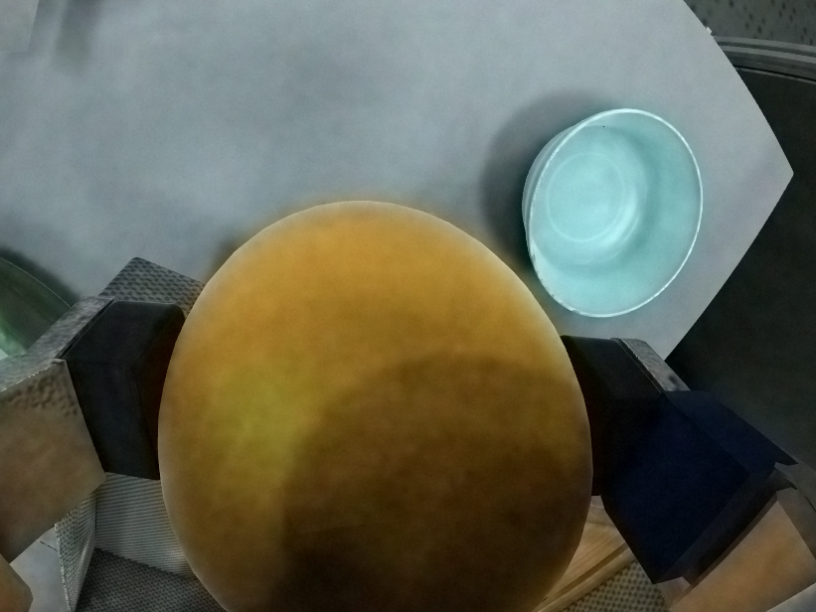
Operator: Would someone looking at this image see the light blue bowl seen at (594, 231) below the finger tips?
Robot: No
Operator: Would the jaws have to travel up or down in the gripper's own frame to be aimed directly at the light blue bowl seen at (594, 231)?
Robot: Down
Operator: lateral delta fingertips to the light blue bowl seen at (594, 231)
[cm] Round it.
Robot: Right by 16 cm
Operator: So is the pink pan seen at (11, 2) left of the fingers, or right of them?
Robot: Left
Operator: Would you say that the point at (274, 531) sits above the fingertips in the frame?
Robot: No
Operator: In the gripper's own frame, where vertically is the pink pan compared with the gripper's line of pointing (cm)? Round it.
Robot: Up by 11 cm
